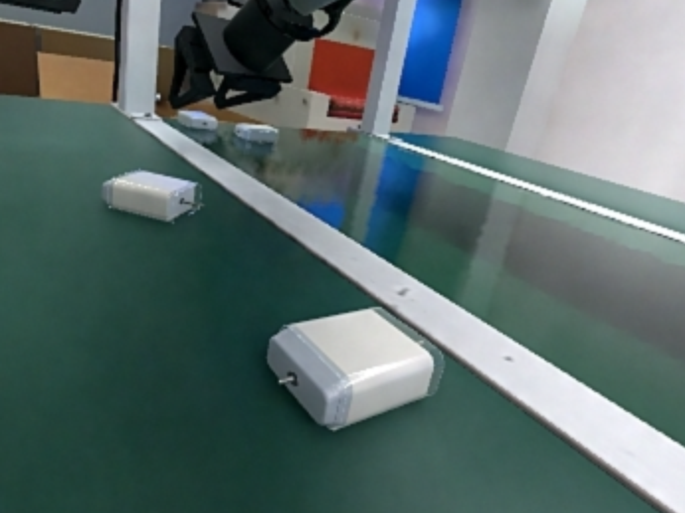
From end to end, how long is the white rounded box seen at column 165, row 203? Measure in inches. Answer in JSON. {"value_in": 2.6}
